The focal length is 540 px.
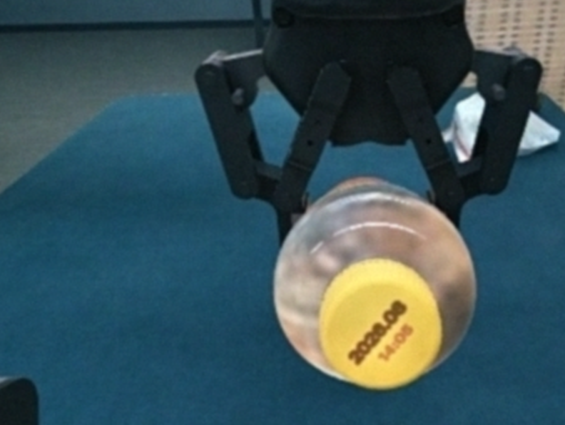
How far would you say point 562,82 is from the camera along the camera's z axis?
2.953 ft

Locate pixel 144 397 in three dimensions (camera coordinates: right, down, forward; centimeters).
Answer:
(-8.3, 11.4, 34.6)

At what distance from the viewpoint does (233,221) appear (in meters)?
0.54

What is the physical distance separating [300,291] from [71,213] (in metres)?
0.47

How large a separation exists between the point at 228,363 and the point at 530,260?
0.26 metres

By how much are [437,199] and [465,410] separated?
0.484 feet

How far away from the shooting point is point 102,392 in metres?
0.35

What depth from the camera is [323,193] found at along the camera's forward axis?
0.57m

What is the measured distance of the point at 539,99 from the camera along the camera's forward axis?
2.415ft

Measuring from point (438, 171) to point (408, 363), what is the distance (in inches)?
4.54

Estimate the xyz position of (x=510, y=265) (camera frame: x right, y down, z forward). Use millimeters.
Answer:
(191, 44, 429)

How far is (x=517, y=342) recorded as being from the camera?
0.35 meters

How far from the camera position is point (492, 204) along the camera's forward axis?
522 mm

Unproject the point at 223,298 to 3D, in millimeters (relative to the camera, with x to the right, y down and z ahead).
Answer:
(-44, 67, 427)

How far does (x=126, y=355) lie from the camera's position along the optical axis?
382 mm

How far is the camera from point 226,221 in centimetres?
53.7

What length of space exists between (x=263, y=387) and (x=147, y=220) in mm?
262

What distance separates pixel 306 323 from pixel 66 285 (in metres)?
0.35
